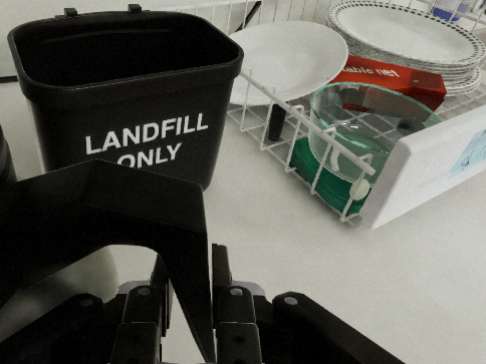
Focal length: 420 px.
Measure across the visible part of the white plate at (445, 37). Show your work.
Real size: about 25.9 cm
Opposite edges: (329, 13), (485, 52)
Apparent size = sqrt((485 - 329)^2 + (52 - 13)^2) = 161 px
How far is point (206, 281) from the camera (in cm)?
15.7
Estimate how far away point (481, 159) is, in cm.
45.3
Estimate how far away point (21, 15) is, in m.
0.57
